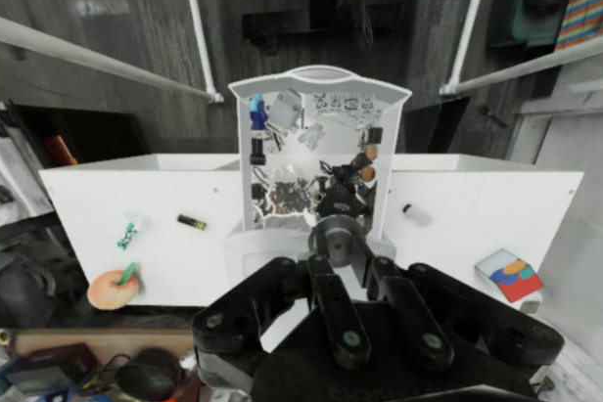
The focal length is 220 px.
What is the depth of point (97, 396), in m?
0.755
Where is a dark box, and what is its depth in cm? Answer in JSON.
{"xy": [39, 377], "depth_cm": 61.3}
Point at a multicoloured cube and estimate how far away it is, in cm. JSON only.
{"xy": [509, 279], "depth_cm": 37.1}
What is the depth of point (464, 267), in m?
0.431
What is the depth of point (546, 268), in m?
1.037
